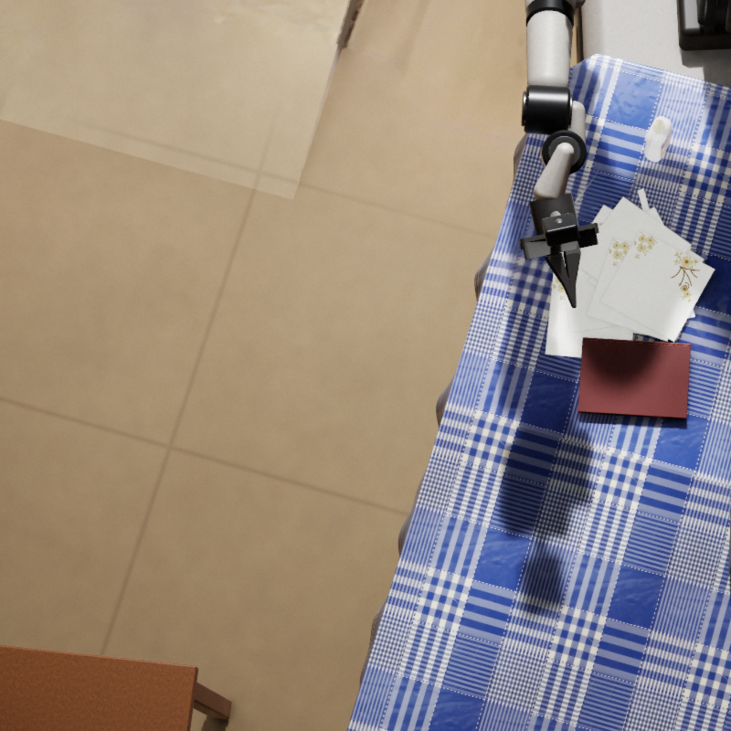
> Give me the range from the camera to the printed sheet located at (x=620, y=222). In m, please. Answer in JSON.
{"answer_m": 3.46}
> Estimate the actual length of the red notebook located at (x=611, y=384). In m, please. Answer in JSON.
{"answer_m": 0.15}
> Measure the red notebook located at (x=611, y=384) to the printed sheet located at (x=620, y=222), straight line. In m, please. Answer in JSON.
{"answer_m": 0.23}
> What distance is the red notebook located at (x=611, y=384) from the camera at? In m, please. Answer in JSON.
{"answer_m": 3.40}
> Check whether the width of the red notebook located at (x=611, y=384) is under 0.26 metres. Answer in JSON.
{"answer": true}
